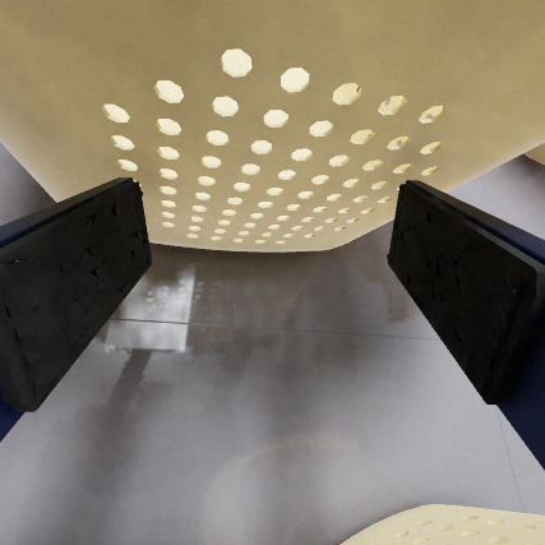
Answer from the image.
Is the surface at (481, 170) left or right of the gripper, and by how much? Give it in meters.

right 0.068

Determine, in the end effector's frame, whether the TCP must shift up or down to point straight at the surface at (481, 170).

up

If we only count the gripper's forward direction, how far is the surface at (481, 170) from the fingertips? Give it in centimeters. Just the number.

1.4

